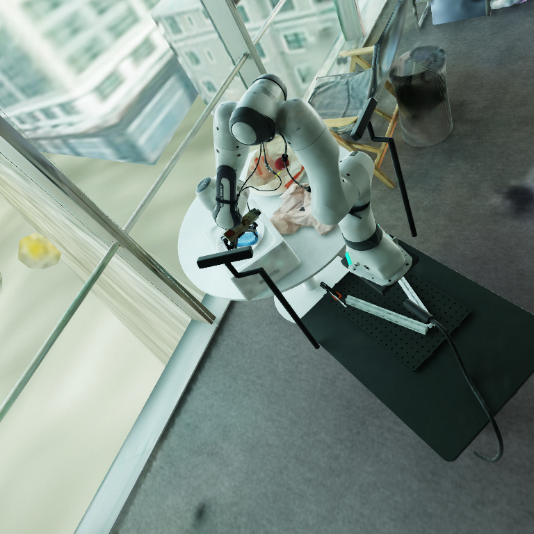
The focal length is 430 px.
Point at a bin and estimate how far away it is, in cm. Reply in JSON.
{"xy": [421, 62], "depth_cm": 258.9}
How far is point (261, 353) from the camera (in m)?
2.543
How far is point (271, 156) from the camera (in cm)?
220.8
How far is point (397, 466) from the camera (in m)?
1.912
